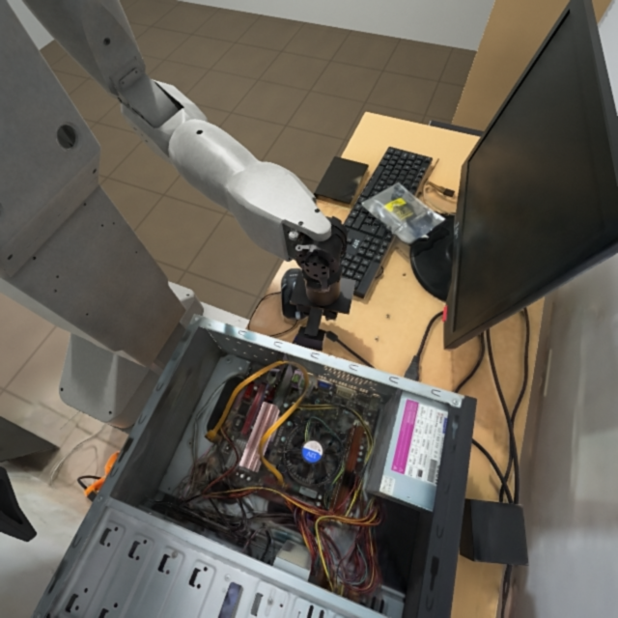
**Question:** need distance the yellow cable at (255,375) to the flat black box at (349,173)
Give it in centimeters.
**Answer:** ~58.5 cm.

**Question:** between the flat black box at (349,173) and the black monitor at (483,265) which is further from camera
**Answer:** The flat black box.

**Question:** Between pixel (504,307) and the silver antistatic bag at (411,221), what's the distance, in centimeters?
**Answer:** ~36.6 cm.

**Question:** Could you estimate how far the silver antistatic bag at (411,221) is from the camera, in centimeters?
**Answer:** ~74.8 cm.

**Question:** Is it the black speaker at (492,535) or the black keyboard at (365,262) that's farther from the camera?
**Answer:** The black keyboard.

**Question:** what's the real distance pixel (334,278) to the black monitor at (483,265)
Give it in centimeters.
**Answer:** ~23.6 cm.

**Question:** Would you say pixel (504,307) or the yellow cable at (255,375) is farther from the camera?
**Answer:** The yellow cable at (255,375).

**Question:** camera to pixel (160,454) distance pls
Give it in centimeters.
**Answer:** ~53.0 cm.

